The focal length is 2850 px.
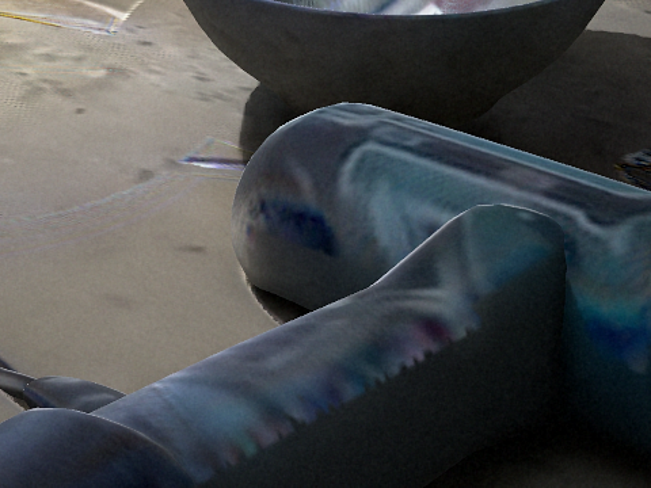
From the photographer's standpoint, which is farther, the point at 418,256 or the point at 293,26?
the point at 293,26

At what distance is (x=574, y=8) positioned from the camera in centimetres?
63.0

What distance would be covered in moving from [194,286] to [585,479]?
10.6cm

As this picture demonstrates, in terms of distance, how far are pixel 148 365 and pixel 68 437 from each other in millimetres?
116

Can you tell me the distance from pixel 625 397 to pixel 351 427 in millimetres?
62

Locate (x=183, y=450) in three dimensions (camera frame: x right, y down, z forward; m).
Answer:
(-0.023, 0.033, 0.458)

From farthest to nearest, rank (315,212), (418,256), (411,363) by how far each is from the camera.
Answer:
(315,212), (418,256), (411,363)

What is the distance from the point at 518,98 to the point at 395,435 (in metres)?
0.201

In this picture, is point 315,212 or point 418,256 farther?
point 315,212

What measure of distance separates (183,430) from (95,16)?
27.5 centimetres

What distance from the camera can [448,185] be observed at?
21.78 inches

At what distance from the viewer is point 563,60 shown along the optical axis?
0.699 meters

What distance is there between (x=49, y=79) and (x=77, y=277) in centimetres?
10.2

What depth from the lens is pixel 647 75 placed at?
69.2cm

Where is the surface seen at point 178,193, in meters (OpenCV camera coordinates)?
(-0.033, -0.011, 0.632)

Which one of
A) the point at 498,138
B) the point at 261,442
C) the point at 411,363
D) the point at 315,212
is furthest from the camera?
the point at 498,138

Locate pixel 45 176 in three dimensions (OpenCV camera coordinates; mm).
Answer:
(-63, -15, 639)

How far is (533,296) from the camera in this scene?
0.522 meters

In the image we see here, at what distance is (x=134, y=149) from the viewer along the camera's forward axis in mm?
652

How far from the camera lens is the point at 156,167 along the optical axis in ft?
2.111

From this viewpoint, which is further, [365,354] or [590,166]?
[590,166]

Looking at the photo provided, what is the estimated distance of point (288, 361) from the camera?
486 mm

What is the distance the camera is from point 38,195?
0.630 metres
